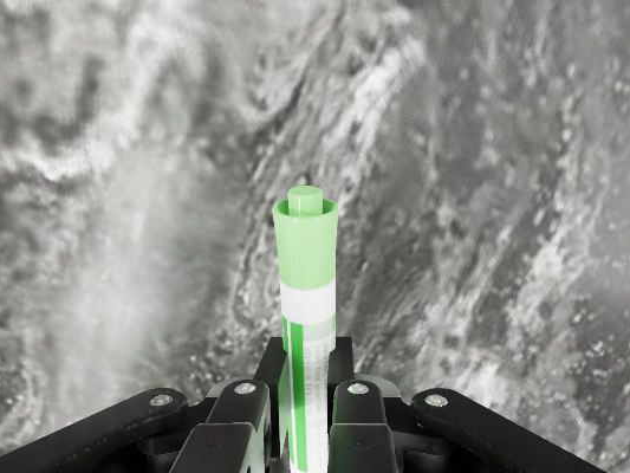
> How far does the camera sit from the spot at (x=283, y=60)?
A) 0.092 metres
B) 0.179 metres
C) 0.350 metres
B
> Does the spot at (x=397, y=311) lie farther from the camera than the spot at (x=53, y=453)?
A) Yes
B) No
A
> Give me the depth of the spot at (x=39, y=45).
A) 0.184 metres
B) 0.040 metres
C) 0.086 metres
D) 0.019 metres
A
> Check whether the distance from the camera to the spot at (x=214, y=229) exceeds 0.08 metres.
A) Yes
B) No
A
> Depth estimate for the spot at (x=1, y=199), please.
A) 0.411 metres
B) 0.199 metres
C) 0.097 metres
B
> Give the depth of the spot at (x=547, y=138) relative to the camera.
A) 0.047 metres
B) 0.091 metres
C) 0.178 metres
C
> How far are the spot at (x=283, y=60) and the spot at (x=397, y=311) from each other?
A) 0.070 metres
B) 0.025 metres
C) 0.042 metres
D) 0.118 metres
D
